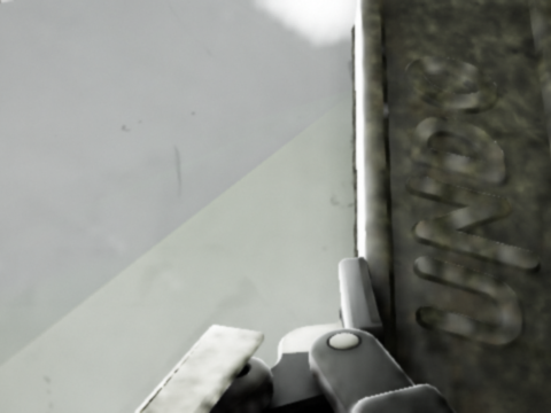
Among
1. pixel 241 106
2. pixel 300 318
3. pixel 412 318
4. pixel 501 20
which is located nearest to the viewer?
pixel 412 318

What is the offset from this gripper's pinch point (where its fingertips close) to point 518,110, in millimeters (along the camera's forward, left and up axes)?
(6, -13, 41)

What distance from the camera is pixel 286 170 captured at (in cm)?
23.1

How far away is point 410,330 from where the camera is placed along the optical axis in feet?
0.50

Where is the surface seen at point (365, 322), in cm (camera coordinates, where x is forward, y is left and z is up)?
(13.1, -1.6, -2.1)

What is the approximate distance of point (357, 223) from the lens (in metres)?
0.19

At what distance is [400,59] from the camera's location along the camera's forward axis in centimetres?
18.2

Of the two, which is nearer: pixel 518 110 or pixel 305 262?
pixel 518 110

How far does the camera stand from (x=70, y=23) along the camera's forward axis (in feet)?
0.89

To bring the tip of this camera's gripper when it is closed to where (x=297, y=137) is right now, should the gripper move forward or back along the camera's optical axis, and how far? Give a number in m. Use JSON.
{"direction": "forward", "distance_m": 0.070}

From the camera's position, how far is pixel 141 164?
0.24 m

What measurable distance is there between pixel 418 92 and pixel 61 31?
0.15 m

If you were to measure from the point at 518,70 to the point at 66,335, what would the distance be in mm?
144

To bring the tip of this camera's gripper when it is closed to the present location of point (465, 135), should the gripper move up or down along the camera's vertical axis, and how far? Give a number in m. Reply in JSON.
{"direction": "up", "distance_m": 0.034}

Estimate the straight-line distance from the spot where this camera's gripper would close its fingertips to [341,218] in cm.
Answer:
6.2

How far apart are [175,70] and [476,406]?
0.16m

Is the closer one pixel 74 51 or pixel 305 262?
pixel 305 262

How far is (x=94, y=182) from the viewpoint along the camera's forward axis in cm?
23.7

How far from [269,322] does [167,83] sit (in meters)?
0.09

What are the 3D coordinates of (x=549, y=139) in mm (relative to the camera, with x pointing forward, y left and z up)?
(168, -63, 16)

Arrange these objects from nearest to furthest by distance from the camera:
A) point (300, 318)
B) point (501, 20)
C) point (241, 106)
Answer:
point (501, 20), point (300, 318), point (241, 106)

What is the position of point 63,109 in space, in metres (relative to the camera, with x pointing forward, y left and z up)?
(0.252, 0.072, 0.033)

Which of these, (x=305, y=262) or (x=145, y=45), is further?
(x=145, y=45)

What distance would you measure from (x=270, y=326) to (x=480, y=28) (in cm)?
9.8

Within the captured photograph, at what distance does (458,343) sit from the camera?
150 millimetres

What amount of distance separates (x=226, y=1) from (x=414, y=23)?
100 mm

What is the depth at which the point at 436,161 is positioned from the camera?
0.17m
